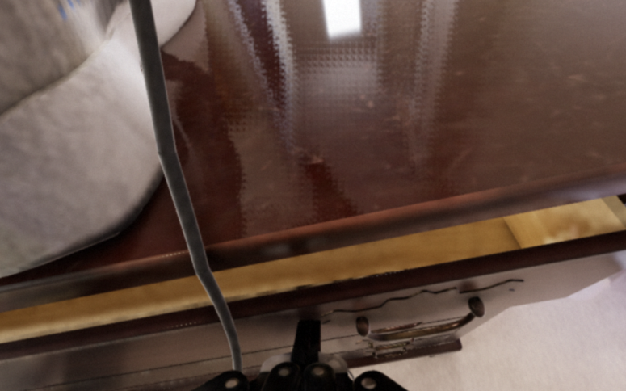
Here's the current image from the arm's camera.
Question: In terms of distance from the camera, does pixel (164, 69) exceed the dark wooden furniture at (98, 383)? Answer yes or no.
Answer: no

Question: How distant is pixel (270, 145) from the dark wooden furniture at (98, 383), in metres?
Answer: Close to 0.543 metres.

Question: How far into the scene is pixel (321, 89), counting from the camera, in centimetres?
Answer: Roughly 13.1 centimetres from the viewpoint.

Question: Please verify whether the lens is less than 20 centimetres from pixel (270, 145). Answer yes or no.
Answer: yes

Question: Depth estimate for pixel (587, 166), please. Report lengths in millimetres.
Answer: Looks like 84 millimetres.

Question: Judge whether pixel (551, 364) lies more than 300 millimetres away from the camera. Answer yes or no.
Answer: yes

